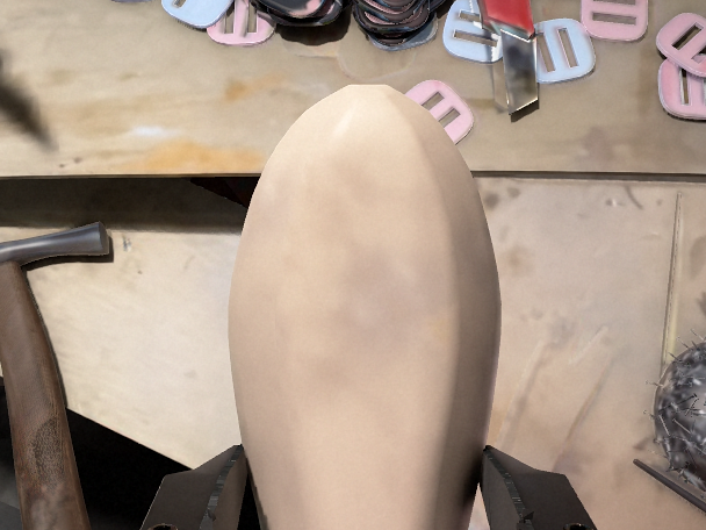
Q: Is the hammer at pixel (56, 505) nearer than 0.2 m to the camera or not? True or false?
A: False
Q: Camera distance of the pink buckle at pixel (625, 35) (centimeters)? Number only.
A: 50.3
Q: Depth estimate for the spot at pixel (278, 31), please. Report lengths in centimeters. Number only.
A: 51.0
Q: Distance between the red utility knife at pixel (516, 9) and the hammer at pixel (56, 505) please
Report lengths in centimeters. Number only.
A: 39.6
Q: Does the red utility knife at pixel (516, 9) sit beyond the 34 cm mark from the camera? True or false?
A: True
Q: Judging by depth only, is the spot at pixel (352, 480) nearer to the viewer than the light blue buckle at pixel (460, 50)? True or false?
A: True
